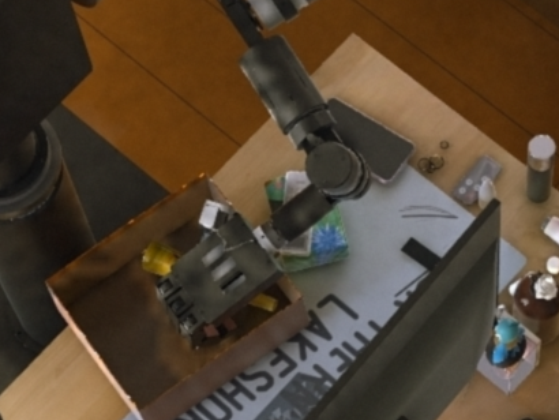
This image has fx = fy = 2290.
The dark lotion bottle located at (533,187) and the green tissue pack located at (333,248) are 0.32m apart.
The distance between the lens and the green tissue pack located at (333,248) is 3.46m.
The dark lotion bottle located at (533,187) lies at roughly 3.47m from the camera.
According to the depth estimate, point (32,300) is 3.64m from the camera.
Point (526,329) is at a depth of 3.33m.
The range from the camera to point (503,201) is 3.53m.
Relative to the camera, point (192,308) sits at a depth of 3.32m.
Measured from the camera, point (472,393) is 3.41m away.
